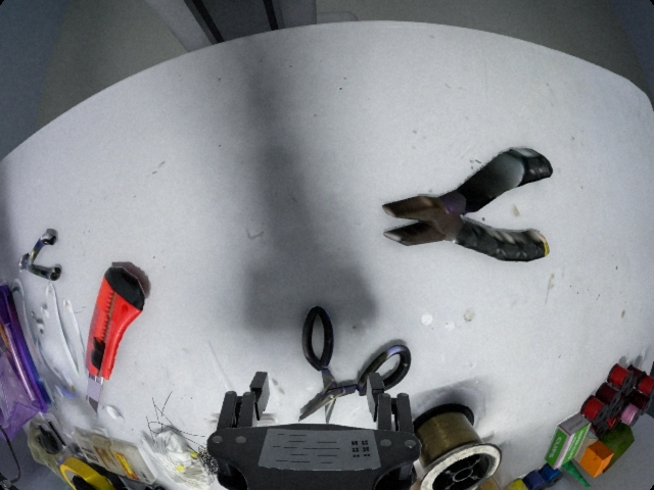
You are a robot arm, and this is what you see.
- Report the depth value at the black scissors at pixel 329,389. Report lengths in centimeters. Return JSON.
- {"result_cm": 20.9}
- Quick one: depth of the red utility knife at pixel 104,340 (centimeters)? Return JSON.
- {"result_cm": 18.8}
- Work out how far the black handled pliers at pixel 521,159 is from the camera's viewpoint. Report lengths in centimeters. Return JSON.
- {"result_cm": 18.6}
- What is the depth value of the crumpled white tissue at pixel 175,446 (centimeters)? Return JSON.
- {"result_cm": 19.7}
